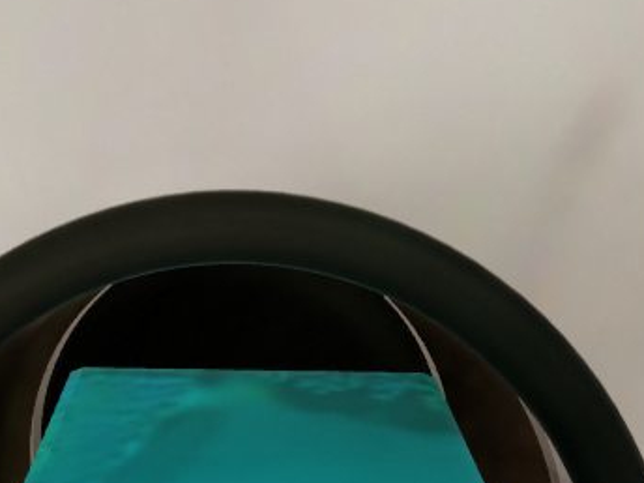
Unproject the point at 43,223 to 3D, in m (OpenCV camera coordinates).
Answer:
(-0.057, -0.004, 0.190)

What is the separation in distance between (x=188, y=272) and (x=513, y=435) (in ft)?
0.258

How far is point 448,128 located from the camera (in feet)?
0.644

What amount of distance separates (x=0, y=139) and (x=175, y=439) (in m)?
0.125

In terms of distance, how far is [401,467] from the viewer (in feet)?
0.261

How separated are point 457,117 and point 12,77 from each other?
0.092m

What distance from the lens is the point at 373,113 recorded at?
19.5 centimetres

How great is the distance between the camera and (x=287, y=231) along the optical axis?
93mm

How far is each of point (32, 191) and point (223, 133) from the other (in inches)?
1.61

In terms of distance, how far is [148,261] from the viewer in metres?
0.093

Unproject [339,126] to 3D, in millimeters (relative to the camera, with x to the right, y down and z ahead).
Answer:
(4, -24, 195)

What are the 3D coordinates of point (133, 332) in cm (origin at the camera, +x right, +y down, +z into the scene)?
(-3.8, 1.8, 18.8)

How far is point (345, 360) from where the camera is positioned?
0.628 ft

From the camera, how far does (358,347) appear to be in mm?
192

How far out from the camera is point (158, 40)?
19.2 cm

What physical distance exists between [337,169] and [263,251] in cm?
10.3

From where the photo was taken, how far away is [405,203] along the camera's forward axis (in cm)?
19.6

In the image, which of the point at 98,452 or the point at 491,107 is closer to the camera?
the point at 98,452

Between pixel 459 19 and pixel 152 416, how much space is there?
133mm
